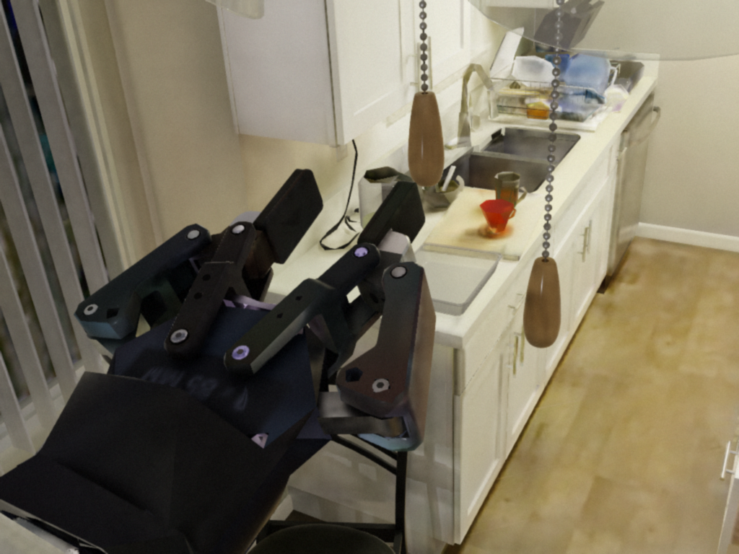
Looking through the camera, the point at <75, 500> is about 20.1 cm away.
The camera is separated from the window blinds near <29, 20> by 149.9 cm.
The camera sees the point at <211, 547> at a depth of 21.3 cm.
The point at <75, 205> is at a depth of 169.2 cm.
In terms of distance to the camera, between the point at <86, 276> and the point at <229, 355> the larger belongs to the point at <86, 276>.
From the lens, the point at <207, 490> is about 21.3 cm away.
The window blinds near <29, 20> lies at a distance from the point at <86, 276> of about 56.8 cm.
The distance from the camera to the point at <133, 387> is 22.7 cm.
